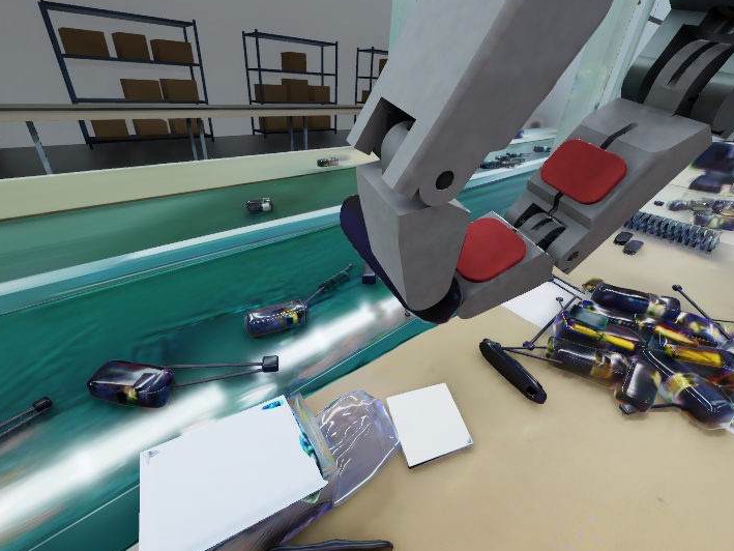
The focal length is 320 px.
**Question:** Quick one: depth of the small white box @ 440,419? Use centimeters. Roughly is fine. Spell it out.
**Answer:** Thirty-eight centimetres.

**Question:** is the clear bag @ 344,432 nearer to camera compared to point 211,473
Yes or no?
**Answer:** No.

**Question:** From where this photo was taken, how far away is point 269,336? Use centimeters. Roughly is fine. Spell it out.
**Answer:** Fifty centimetres.

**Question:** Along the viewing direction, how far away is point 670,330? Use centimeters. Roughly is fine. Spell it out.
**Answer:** Fifty centimetres.

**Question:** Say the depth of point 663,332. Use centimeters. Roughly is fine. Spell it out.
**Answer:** Fifty centimetres.

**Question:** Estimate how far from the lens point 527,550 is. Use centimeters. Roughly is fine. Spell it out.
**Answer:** Twenty-eight centimetres.

